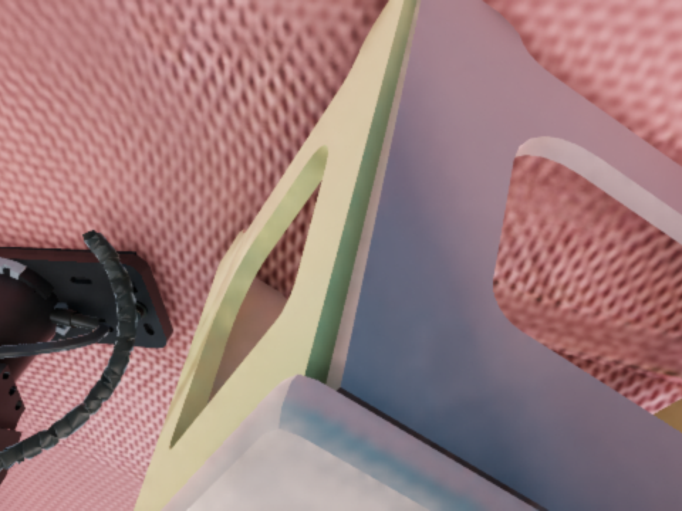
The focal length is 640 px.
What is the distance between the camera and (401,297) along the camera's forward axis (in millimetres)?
145

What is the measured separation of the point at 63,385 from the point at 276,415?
437 mm

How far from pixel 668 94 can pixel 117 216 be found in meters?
0.288

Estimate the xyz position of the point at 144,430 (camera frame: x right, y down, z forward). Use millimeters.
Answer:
(-157, 140, 507)

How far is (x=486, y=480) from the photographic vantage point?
0.422 ft

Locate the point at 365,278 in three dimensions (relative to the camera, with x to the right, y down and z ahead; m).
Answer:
(0.005, 0.005, 0.143)

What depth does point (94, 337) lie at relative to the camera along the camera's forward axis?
14.75 inches

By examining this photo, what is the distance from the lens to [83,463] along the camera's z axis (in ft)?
1.844

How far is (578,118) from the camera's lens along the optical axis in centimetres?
24.0

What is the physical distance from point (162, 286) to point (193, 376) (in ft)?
0.491

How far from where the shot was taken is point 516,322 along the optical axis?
35.4 cm

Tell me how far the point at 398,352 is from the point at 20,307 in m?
0.319

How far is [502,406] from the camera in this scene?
142 millimetres

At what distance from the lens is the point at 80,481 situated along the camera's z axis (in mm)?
584

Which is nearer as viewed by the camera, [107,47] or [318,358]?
[318,358]

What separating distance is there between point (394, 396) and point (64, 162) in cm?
29.2

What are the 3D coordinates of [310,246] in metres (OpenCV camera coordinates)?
(-0.009, -0.003, 0.181)

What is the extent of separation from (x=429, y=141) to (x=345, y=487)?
10.5 centimetres

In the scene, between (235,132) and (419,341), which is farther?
(235,132)

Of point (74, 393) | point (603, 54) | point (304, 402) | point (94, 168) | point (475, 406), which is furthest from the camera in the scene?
point (74, 393)

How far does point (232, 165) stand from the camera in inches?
13.08

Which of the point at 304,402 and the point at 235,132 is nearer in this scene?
the point at 304,402

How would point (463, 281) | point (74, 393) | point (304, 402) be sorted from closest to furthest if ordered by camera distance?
point (304, 402), point (463, 281), point (74, 393)
